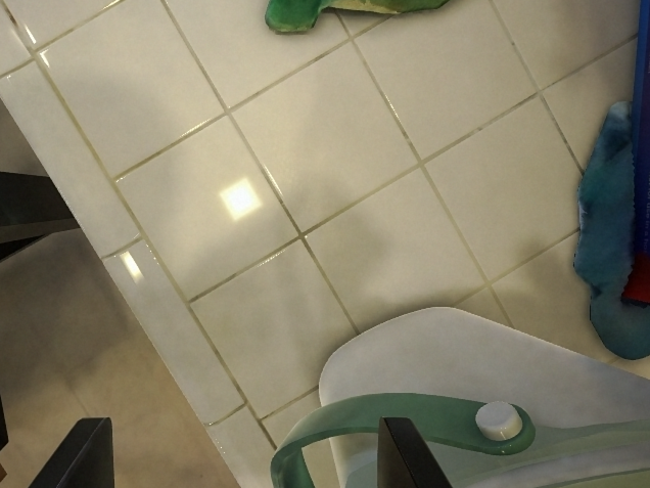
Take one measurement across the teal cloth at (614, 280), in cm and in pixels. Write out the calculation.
True size ≈ 17.8 cm
Endpoints: (597, 140), (624, 358)
Size in pixels = √((624 - 597)² + (358 - 140)²) = 220 px
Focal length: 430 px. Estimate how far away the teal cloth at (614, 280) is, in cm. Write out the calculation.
Distance from the camera = focal length × true size / size in pixels = 430 × 17.8 / 220 = 34.8 cm
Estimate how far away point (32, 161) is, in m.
1.213
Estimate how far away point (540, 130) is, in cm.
34.1
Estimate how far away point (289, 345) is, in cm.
33.9
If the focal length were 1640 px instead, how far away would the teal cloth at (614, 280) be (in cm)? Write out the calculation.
Distance from the camera = focal length × true size / size in pixels = 1640 × 17.8 / 220 = 132.7 cm
